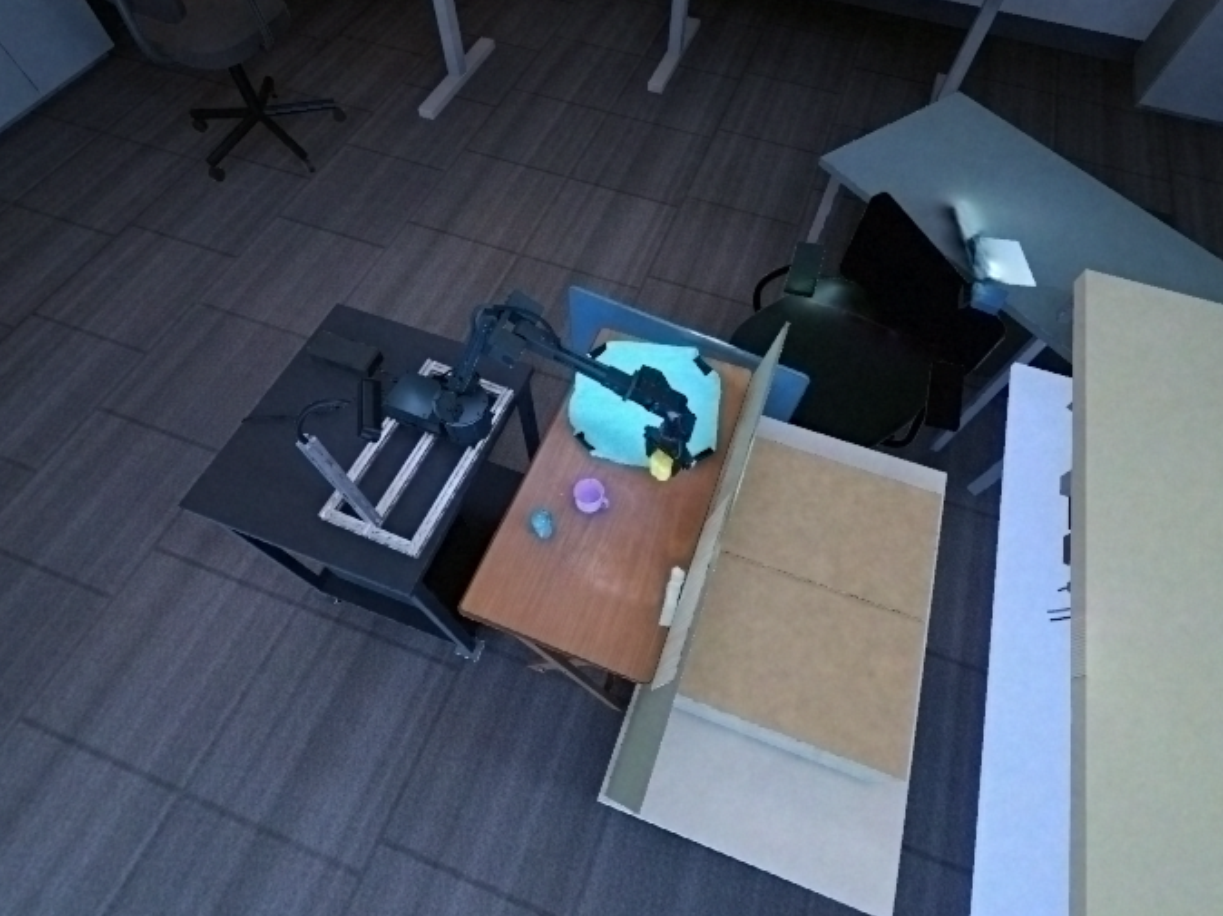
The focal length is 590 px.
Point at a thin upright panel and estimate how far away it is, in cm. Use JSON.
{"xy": [701, 568], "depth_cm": 91.4}
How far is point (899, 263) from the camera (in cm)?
154.7
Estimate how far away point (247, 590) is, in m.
1.687
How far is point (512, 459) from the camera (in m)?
1.905
